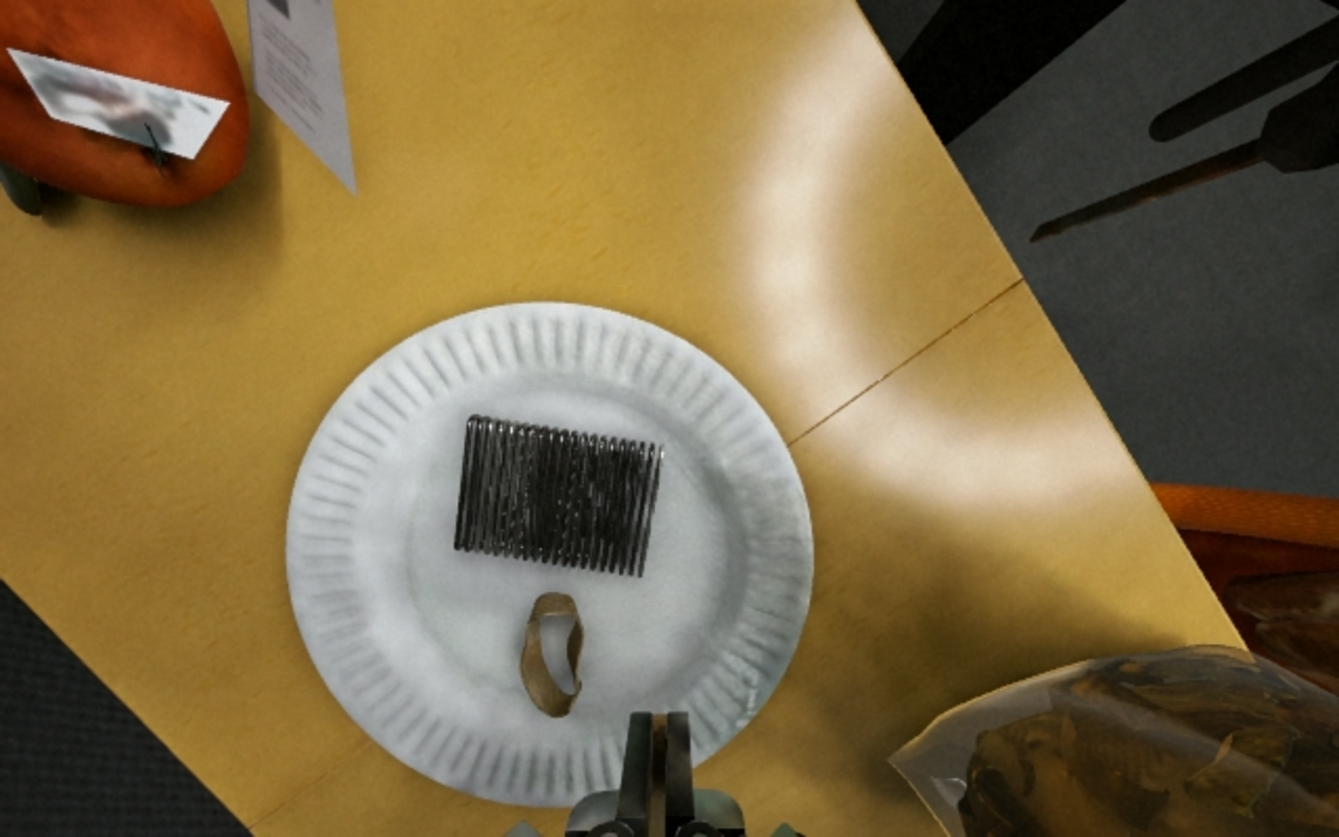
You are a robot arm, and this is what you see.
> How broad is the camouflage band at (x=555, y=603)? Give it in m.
0.028
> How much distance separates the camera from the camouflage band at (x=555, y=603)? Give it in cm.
17.8
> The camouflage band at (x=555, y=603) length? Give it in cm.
5.3
